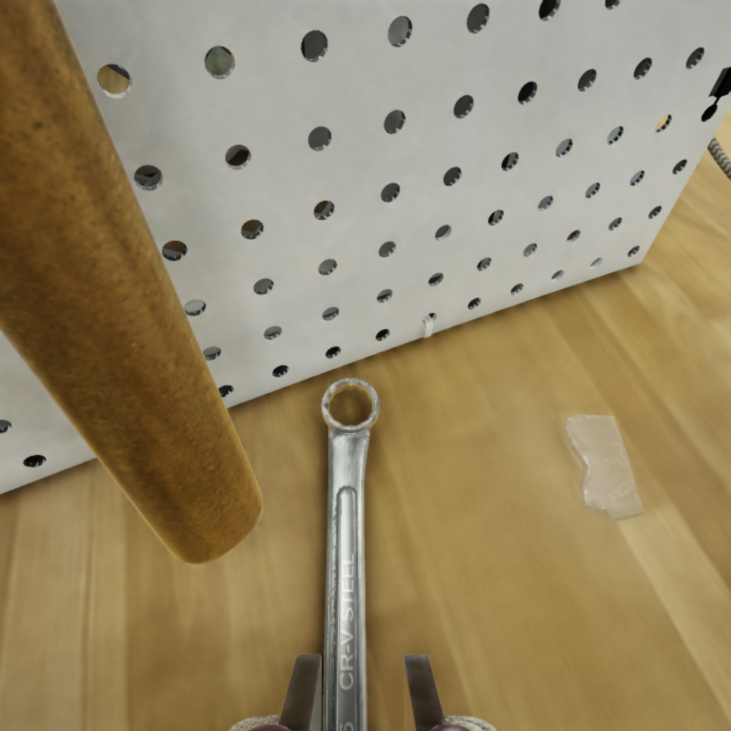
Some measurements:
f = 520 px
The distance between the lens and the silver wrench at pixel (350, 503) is 20 cm.
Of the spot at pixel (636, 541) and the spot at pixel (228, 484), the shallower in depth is the spot at pixel (228, 484).
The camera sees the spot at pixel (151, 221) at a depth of 15 cm.
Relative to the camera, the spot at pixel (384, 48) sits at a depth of 14 cm.
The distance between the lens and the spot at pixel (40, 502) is 21 cm.
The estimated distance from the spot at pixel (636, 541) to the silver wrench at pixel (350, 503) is 11 cm.
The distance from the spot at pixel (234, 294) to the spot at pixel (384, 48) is 9 cm.
